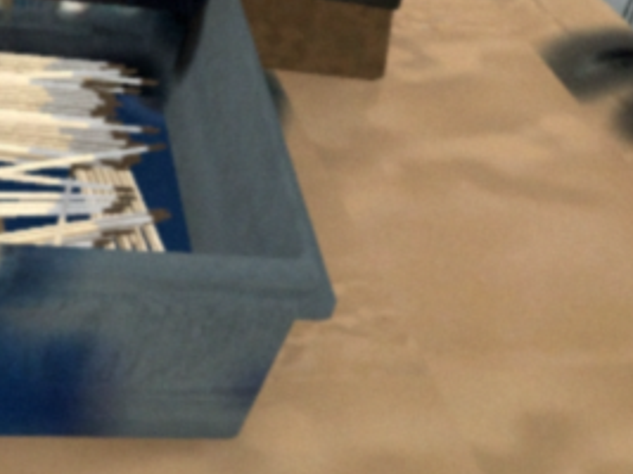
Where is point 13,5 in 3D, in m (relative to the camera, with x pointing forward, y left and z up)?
(0.874, 0.223, 0.170)

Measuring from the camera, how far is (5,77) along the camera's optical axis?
857 millimetres

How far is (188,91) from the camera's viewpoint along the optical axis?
2.875 ft

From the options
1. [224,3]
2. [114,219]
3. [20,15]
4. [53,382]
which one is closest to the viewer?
[53,382]

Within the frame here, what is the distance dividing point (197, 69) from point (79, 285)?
0.33m

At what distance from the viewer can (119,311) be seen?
0.58 metres

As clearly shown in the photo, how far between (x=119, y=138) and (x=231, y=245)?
6.06 inches

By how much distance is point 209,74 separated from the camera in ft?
2.72

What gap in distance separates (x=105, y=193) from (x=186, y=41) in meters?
0.17

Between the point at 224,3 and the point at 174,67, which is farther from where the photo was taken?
the point at 174,67

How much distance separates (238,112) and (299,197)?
0.10 metres

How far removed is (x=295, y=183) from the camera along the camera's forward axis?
69.3 centimetres

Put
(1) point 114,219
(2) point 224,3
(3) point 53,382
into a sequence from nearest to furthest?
1. (3) point 53,382
2. (1) point 114,219
3. (2) point 224,3

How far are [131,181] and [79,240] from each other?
0.280ft

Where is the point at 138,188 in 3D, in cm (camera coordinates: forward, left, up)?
(83.8, 12.5, 3.4)

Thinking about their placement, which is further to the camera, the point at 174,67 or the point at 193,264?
the point at 174,67

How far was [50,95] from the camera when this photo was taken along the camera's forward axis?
33.80 inches

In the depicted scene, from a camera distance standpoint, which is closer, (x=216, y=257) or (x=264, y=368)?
(x=216, y=257)

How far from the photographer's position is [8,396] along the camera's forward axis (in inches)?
24.19

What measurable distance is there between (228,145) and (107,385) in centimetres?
20.4

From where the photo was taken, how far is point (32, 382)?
24.03 inches

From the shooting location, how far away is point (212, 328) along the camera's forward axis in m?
0.61

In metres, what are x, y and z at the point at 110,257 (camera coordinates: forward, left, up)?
(0.576, 0.100, -0.010)
